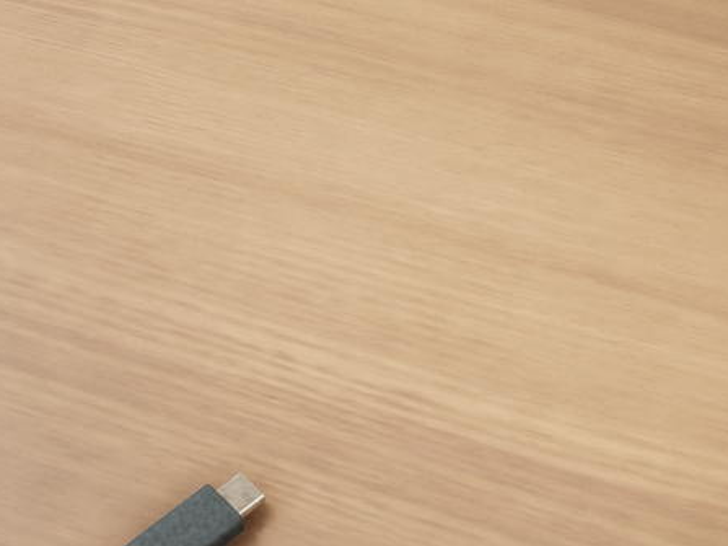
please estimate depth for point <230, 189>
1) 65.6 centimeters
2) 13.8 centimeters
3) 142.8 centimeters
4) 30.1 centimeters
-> 4) 30.1 centimeters
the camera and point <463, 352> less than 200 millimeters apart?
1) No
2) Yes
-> 1) No
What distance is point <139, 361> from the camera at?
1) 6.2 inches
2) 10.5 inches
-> 2) 10.5 inches
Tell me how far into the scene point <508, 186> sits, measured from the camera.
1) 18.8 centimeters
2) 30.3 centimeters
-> 2) 30.3 centimeters
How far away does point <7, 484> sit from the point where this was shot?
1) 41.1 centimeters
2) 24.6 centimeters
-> 2) 24.6 centimeters
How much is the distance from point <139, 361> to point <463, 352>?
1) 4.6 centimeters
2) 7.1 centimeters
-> 2) 7.1 centimeters
